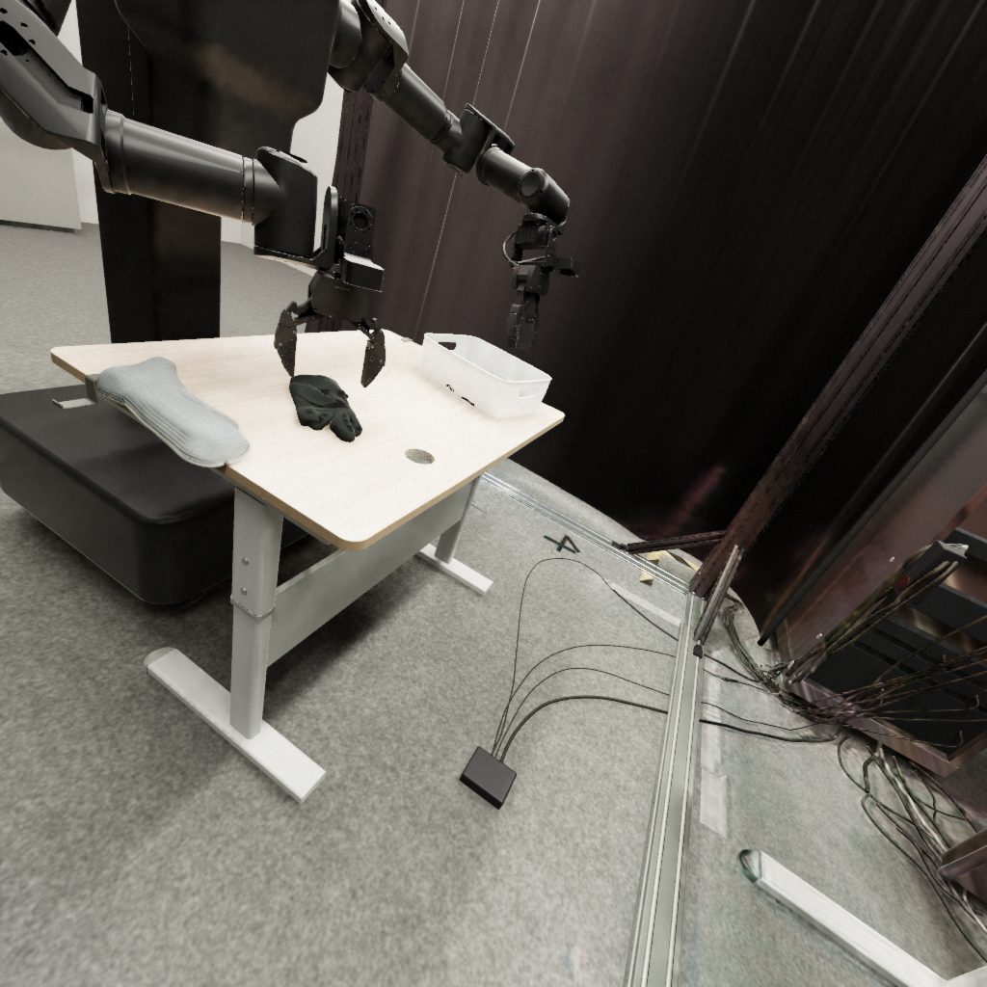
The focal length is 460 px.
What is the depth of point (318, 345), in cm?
104.6
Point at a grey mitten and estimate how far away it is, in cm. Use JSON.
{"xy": [130, 384], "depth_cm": 60.1}
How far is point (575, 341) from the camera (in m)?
2.096
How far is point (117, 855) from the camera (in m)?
0.709
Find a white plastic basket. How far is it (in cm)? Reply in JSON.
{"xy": [522, 378], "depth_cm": 113.1}
